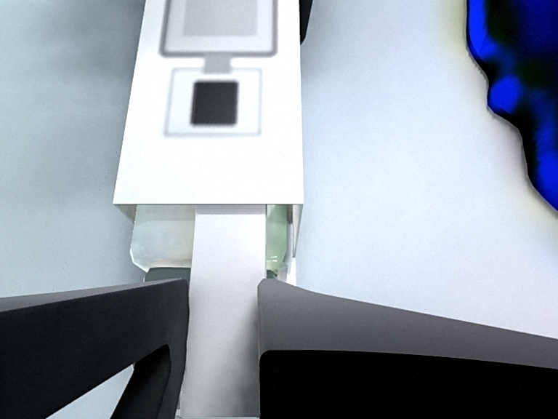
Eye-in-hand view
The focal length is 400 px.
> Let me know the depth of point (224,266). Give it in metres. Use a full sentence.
Point (224,266) appears at a camera distance of 0.083 metres.
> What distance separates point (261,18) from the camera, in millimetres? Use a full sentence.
The distance between the lens and point (261,18) is 104 millimetres.
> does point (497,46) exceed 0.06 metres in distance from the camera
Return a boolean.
True
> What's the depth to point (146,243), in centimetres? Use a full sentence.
The camera is separated from point (146,243) by 8.7 centimetres.
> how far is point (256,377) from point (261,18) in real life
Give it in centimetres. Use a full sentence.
The real-world distance between point (261,18) and point (256,377) is approximately 8.7 centimetres.
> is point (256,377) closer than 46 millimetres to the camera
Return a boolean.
False
